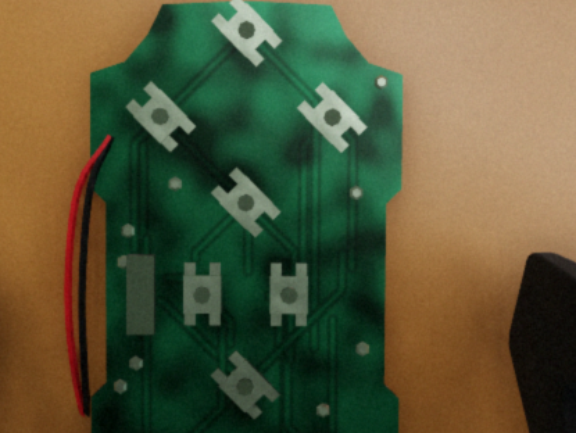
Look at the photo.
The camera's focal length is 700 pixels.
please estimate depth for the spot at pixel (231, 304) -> 90 mm.
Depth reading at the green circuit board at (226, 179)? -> 88 mm.
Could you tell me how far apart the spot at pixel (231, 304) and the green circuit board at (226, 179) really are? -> 16 mm.
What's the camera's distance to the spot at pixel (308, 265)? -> 90 mm.
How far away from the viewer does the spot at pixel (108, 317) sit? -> 89 mm.
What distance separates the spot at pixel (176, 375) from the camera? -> 90 mm.
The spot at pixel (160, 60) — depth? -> 86 mm.
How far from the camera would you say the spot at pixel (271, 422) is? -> 91 mm.
